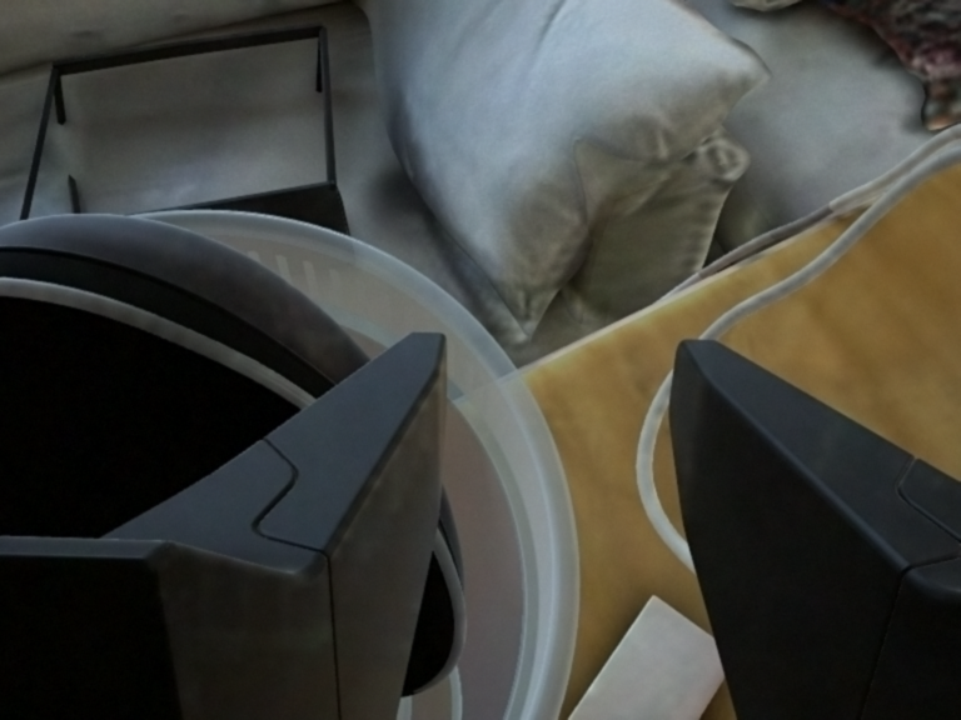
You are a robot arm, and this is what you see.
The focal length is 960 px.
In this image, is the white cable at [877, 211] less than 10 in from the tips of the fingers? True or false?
True
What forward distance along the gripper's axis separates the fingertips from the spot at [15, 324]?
Approx. 4.0 cm
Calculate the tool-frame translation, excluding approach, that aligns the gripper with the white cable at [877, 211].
Right 8.4 cm and down 2.4 cm
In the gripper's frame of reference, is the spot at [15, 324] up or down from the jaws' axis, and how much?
Down 1.3 cm
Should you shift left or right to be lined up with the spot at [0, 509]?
Left
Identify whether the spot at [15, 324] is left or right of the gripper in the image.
Left
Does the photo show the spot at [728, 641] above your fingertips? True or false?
False
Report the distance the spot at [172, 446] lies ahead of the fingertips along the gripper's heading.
Approx. 6.3 cm
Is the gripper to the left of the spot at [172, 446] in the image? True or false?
False
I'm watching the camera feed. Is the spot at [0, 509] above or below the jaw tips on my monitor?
Below
